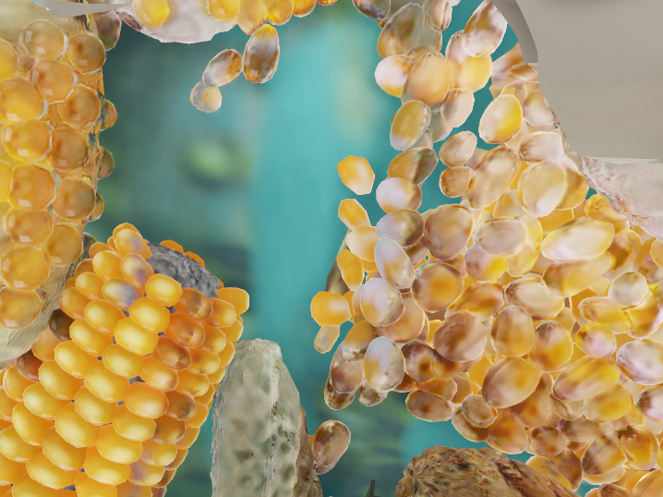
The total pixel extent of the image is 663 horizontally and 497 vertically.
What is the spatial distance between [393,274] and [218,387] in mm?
44

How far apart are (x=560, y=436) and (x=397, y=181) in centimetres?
6.0

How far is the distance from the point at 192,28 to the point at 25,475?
8.2cm

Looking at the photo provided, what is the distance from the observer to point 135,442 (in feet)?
0.26

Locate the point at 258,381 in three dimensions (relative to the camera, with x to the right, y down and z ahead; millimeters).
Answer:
(-15, 26, 95)

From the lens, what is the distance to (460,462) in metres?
0.09

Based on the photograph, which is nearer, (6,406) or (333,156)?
(6,406)

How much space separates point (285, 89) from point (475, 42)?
3.6cm

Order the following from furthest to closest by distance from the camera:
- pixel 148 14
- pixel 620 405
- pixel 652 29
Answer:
pixel 620 405 > pixel 148 14 > pixel 652 29

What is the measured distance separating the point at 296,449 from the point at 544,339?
51 millimetres

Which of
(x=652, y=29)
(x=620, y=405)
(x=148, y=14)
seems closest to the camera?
(x=652, y=29)

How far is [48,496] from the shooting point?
0.239ft

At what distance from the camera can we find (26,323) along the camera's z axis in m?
0.07

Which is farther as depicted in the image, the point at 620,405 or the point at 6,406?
the point at 620,405

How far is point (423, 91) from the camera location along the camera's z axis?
10.1 cm

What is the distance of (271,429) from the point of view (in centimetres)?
9.4

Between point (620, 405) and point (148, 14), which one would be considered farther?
point (620, 405)

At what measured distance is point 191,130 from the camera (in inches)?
4.00

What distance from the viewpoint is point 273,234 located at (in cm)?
10.8

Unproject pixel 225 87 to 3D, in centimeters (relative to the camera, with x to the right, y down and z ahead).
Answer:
(-2.3, -3.4, 10.1)

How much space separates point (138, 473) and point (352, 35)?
0.307 feet

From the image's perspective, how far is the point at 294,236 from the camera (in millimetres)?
108

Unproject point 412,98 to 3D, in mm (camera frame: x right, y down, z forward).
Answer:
(15, -30, 102)
